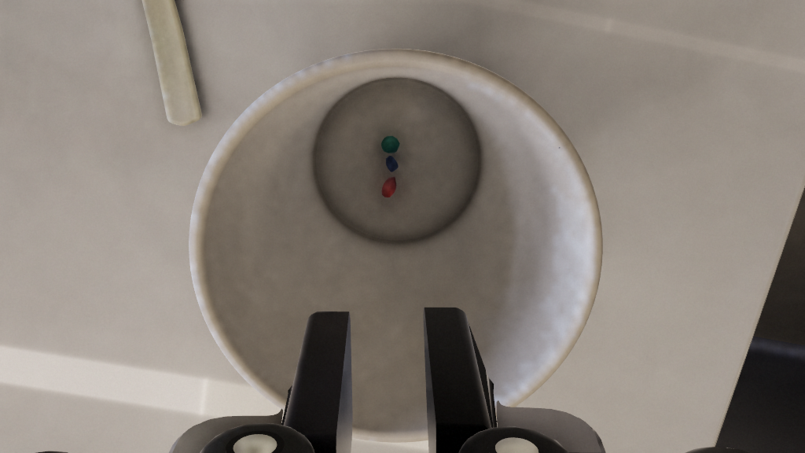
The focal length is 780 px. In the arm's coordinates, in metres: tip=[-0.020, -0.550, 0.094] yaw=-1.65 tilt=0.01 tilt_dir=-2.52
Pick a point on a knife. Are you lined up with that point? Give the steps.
Knife: pixel (179, 111)
Where the gripper would land: (396, 169)
Offset right in the picture ≈ -0.074 m
Offset up in the picture ≈ 0.018 m
Picture right, in the arm's axes = (cos(yaw), sin(yaw)) = (cos(-1.65), sin(-1.65)) = (-0.079, -0.997)
Picture up, in the arm's axes = (-sin(yaw), cos(yaw)) = (0.997, -0.079)
Move = offset right × picture right + offset up × picture up = -0.074 × (-0.079, -0.997) + 0.018 × (0.997, -0.079) = (0.024, 0.072) m
Target = tip + move = (-0.020, -0.550) + (0.024, 0.072) = (0.004, -0.478) m
Distance to move = √(0.024² + 0.072²) = 0.076 m
Lined up (within 0.02 m)? 0.076 ≥ 0.02, so no
